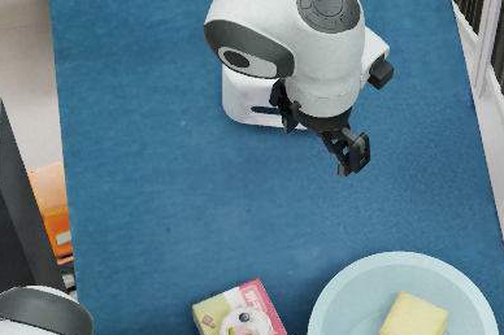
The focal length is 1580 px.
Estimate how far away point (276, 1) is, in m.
1.717
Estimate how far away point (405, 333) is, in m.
2.082
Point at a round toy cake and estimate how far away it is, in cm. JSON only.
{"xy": [253, 329], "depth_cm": 207.0}
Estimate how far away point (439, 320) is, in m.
2.090
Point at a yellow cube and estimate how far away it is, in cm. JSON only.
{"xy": [402, 323], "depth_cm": 208.7}
